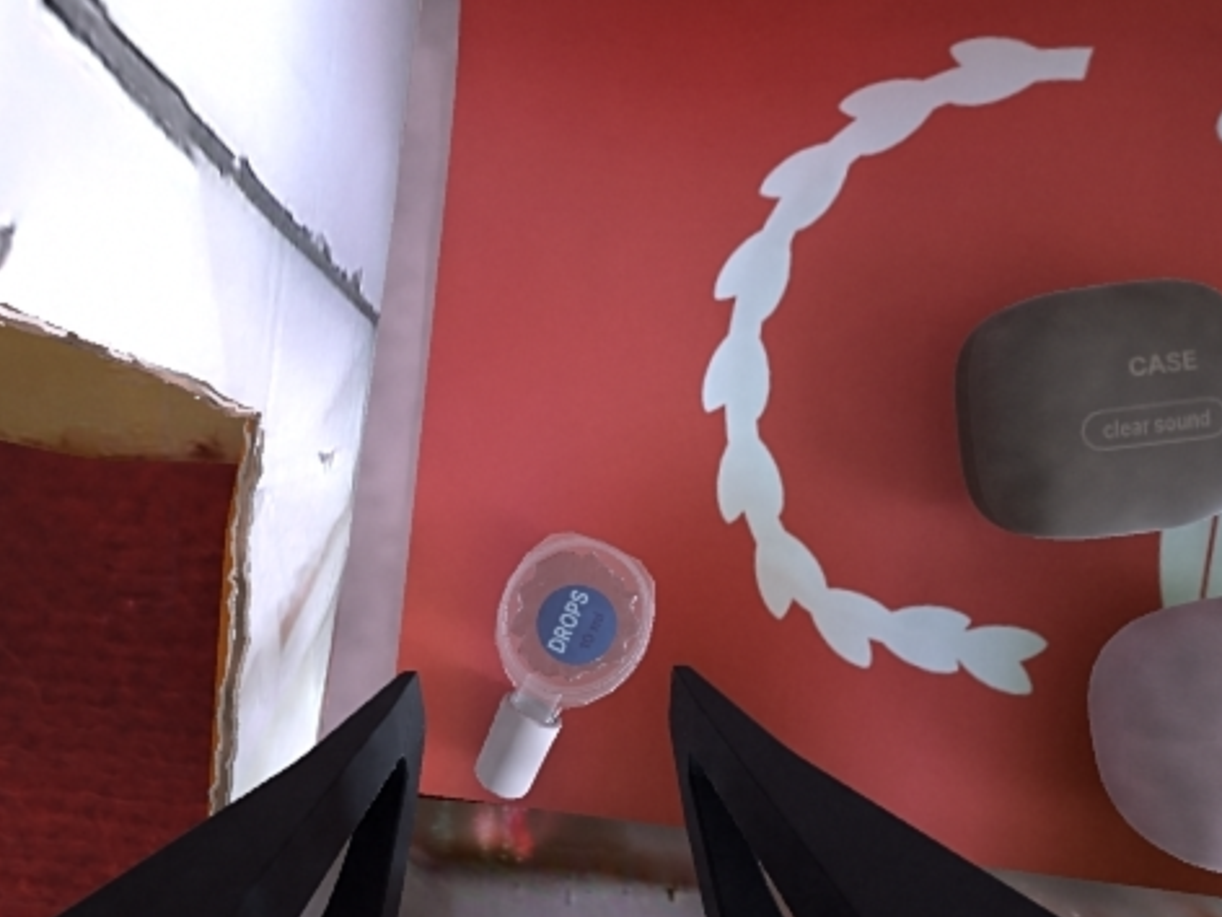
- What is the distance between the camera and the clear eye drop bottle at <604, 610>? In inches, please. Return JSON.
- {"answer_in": 4.8}
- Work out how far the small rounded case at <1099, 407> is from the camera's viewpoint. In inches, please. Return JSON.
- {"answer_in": 4.3}
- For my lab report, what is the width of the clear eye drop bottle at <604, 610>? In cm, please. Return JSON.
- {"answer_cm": 3.2}
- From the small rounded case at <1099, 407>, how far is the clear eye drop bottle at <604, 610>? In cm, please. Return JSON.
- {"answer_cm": 10.0}
